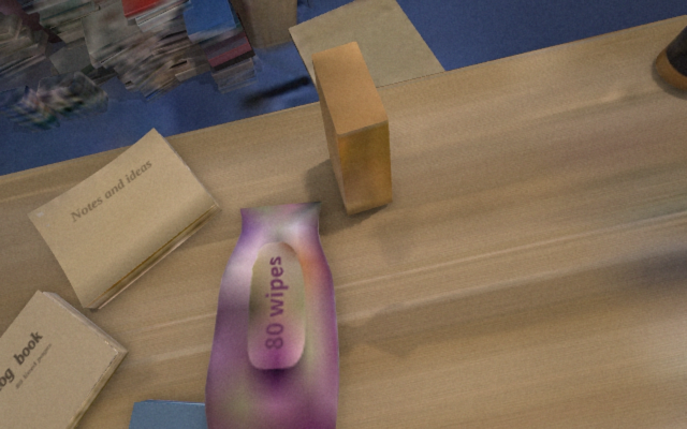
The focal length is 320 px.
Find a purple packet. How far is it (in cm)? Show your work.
Position in the image: (265, 276)
Endpoints: (216, 315), (336, 315)
Size in pixels = 336 − 216 = 120 px
Real size ≈ 11.3 cm
Depth = focal length × real size / size in pixels = 320 × 11.3 / 120 = 30.1 cm
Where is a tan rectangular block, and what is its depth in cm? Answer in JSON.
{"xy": [347, 114], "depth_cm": 24.1}
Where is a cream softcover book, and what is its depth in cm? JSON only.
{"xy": [121, 211], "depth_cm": 39.2}
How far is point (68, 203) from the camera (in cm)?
39.8
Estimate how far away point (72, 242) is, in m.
0.382
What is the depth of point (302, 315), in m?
0.291
